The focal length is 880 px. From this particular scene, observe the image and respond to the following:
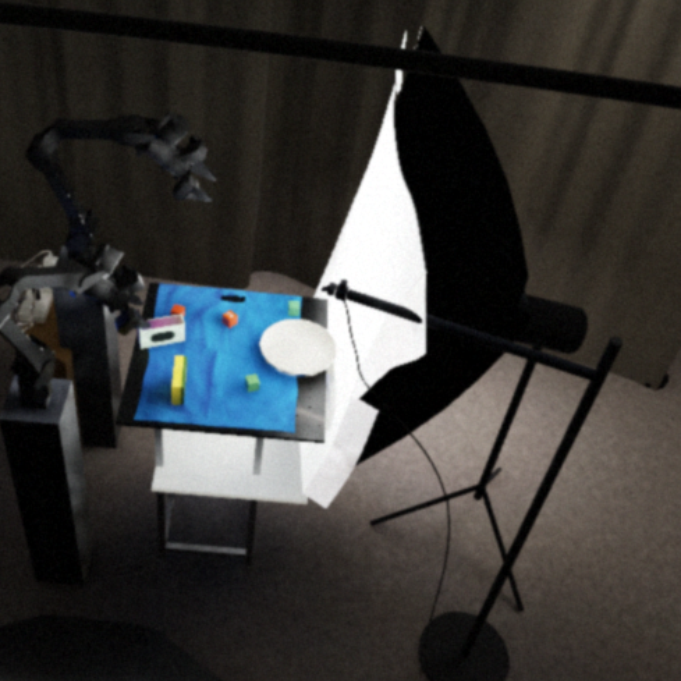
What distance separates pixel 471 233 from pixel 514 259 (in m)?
0.126

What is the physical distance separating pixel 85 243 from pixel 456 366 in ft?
3.401

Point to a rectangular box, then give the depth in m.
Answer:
(162, 330), 2.226 m

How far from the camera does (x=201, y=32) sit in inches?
33.67

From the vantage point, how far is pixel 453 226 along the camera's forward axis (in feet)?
7.325

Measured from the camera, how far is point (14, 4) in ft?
2.769

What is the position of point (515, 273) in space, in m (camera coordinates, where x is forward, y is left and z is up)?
(2.198, -0.432, 0.165)

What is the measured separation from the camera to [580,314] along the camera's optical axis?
2.181 meters

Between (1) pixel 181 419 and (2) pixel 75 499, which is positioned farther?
(2) pixel 75 499

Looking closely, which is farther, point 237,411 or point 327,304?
point 327,304

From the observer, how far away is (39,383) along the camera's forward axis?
200.6 cm

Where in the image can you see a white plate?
(286,344)

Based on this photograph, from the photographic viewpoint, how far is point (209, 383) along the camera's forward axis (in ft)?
7.192

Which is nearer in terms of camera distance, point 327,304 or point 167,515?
point 327,304

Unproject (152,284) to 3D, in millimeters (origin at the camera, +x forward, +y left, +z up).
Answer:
(2421, 520, 154)

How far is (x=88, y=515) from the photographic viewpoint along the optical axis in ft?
8.355

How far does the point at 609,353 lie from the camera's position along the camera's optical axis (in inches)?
65.85

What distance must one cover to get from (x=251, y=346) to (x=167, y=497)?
2.388 feet

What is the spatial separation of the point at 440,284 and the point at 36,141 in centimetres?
108.7
